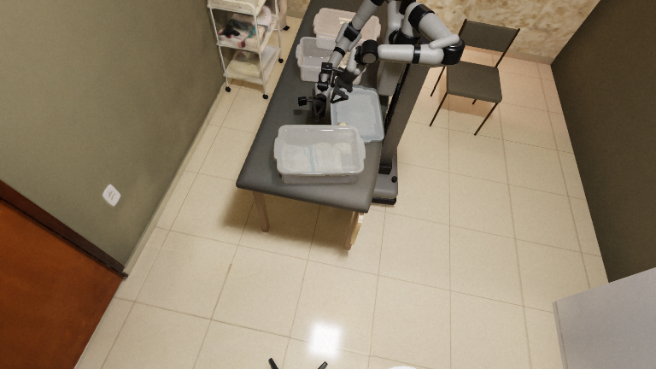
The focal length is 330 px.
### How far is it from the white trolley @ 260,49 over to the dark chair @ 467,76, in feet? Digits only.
5.4

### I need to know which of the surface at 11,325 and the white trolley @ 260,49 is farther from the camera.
white trolley @ 260,49

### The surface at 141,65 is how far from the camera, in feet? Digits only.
5.8

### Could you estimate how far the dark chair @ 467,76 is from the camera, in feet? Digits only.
8.6

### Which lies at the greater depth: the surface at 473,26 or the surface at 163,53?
surface at 473,26

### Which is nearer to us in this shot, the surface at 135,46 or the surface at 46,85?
surface at 46,85

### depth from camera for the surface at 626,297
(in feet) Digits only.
5.3

